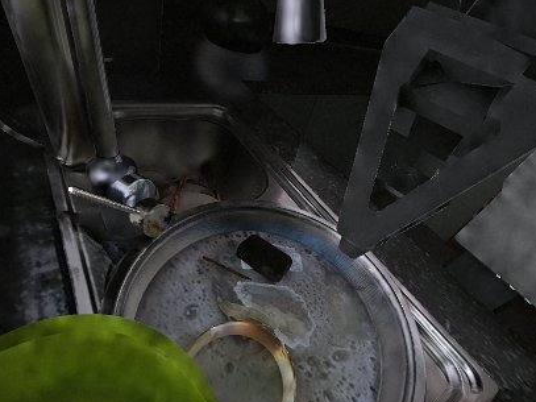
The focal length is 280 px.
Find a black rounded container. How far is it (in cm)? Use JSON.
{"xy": [241, 32], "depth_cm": 89.5}
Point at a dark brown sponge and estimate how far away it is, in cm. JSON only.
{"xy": [254, 248], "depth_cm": 40.5}
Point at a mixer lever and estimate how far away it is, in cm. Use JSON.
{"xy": [150, 219], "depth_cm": 29.2}
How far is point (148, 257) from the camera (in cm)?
32.8
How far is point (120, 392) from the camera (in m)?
0.198
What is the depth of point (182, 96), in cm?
62.5
